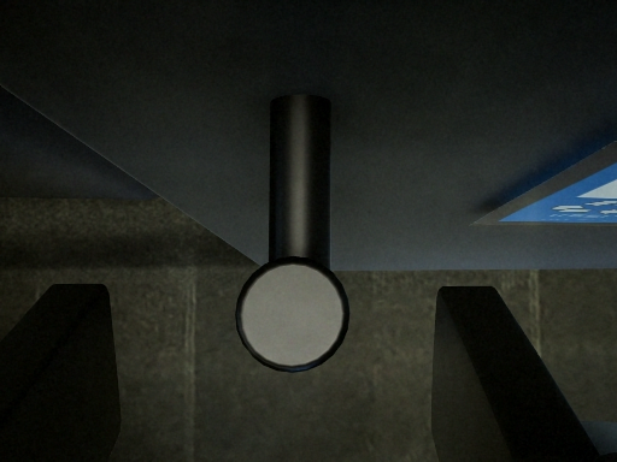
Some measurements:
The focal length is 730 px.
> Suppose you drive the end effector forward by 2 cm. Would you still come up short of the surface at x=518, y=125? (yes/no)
Yes.
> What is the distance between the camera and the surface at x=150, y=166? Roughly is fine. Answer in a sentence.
It's 15 cm away.
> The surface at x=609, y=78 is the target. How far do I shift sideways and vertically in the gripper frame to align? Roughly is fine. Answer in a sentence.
The alignment correction needed for the surface at x=609, y=78 in the end effector's frame is 4 cm to the right and 3 cm up.
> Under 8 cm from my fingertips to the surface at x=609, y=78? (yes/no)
Yes.
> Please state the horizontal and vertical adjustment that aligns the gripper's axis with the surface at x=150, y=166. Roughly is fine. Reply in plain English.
Needs 3 cm to the left and 1 cm up to point at the surface at x=150, y=166.
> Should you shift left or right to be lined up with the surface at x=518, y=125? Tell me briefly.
Right!
